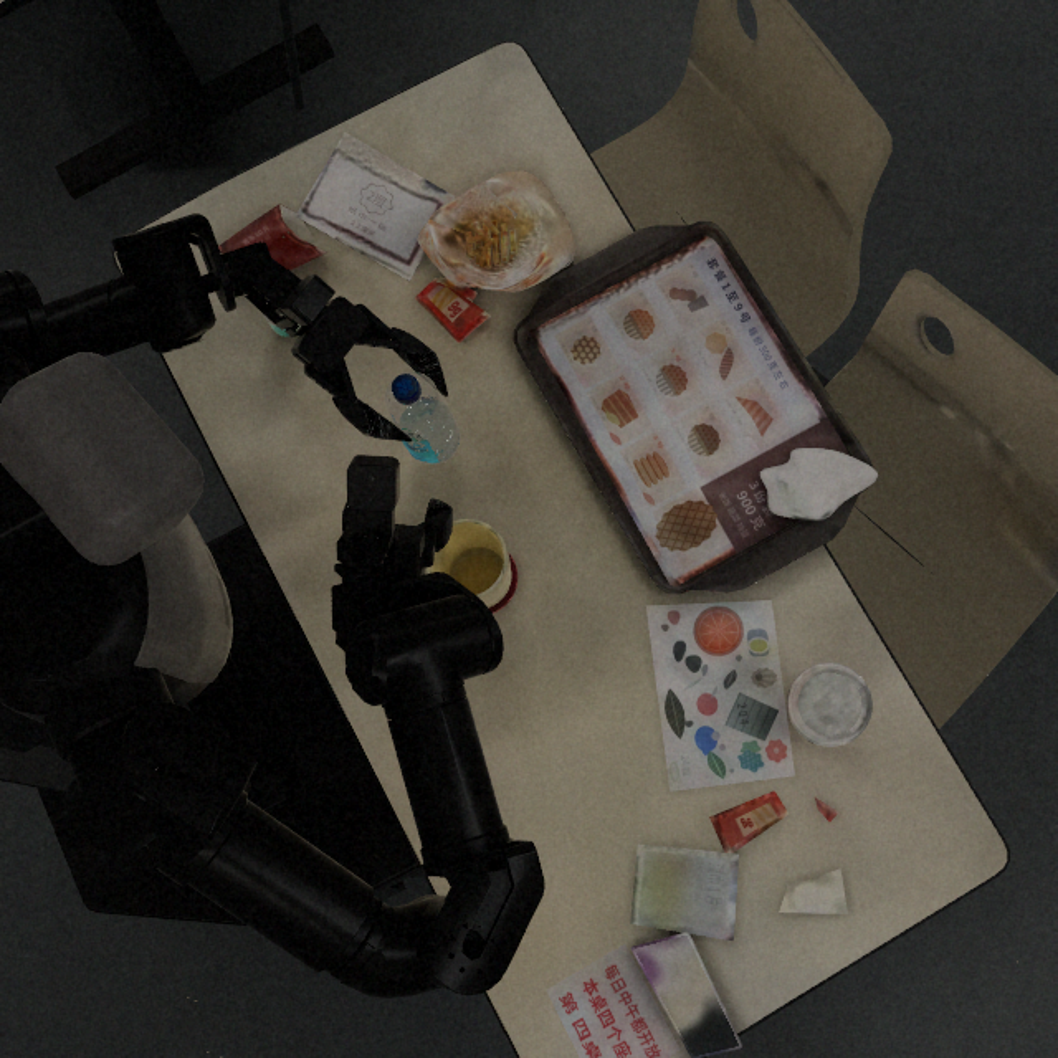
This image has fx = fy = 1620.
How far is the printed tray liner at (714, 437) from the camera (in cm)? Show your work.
Physical span ≈ 36.4 cm
Endpoints: (626, 279), (768, 535)
Span in pixels = √((768 − 626)² + (535 − 279)²) = 293 px
Depth = focal length × physical span / span in pixels = 1620 × 36.4 / 293 = 201.3 cm
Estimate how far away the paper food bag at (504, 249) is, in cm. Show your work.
Physical span ≈ 14.7 cm
Endpoints: (468, 190), (528, 287)
Span in pixels = √((528 − 468)² + (287 − 190)²) = 114 px
Depth = focal length × physical span / span in pixels = 1620 × 14.7 / 114 = 208.9 cm
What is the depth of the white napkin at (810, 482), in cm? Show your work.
Physical span ≈ 11.3 cm
Endpoints: (770, 509), (852, 456)
Span in pixels = √((852 − 770)² + (509 − 456)²) = 98 px
Depth = focal length × physical span / span in pixels = 1620 × 11.3 / 98 = 186.8 cm
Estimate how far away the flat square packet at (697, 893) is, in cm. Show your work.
Physical span ≈ 11.4 cm
Endpoints: (633, 887), (735, 897)
Span in pixels = √((735 − 633)² + (897 − 887)²) = 102 px
Depth = focal length × physical span / span in pixels = 1620 × 11.4 / 102 = 181.1 cm
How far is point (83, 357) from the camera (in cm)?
127.5
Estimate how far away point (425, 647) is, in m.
1.42
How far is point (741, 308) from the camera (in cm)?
197.6
